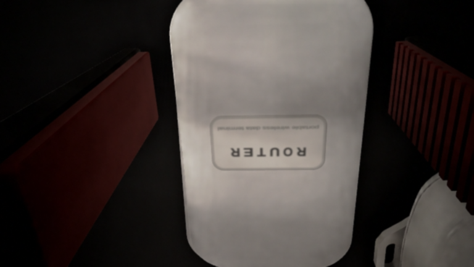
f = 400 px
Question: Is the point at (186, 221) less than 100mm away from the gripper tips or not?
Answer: yes

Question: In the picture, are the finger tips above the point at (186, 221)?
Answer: yes

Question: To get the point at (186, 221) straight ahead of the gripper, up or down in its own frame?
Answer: down

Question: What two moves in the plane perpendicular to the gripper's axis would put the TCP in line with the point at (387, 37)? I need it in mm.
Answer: 38mm to the right / 10mm up

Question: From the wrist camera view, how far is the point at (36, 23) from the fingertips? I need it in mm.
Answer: 79mm

